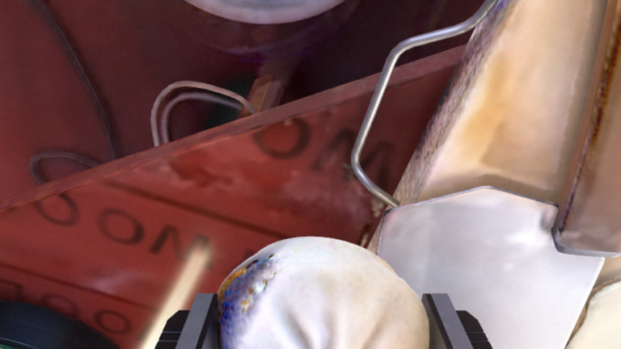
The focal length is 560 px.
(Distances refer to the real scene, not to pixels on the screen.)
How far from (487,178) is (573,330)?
0.101 m

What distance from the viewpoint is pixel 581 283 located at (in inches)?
9.13

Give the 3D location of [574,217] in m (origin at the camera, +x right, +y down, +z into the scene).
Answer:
(0.093, 0.015, 0.197)

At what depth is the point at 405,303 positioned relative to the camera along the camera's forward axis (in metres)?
0.151

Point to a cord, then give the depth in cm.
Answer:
(106,117), 80.1 cm

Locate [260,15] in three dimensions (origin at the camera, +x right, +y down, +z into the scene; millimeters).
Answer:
(-37, -118, 416)

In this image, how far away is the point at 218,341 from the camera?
0.160 metres

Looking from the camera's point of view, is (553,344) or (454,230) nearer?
(454,230)

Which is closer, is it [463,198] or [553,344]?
[463,198]

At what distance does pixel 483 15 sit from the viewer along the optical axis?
0.606 ft

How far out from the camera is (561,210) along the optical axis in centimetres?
20.3

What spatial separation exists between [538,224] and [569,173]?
0.090 ft

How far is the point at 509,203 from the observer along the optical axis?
0.211 metres

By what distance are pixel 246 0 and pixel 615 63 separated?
0.314 meters

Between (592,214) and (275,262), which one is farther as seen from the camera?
(592,214)

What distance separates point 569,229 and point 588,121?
0.044 m

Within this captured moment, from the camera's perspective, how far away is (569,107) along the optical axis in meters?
0.187

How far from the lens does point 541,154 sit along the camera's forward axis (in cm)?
20.1
